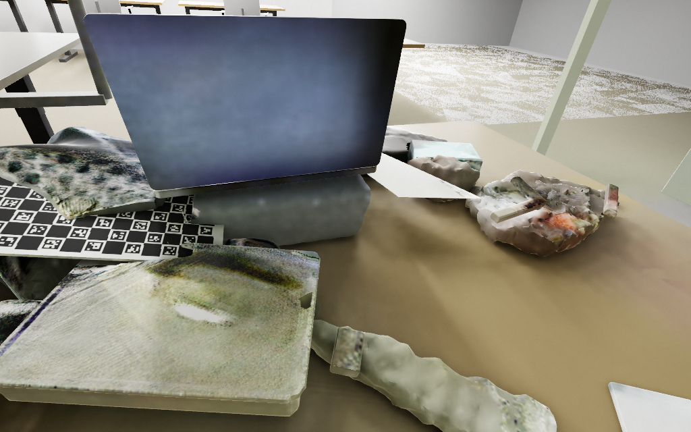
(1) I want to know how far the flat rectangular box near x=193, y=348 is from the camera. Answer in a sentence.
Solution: Relative to the camera, the flat rectangular box near x=193, y=348 sits at a depth of 32.7 centimeters.
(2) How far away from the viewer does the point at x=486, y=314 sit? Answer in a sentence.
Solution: The point at x=486, y=314 lies at roughly 48.6 centimeters from the camera.
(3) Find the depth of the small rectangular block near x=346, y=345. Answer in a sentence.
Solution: The small rectangular block near x=346, y=345 lies at roughly 35.9 centimeters from the camera.
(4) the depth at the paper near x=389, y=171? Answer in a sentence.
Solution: The paper near x=389, y=171 has a depth from the camera of 65.8 centimeters.
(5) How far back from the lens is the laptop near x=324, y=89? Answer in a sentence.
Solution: The camera sees the laptop near x=324, y=89 at a depth of 44.2 centimeters.
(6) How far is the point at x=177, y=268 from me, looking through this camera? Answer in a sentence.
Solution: Looking through the camera, the point at x=177, y=268 is about 40.8 centimeters away.
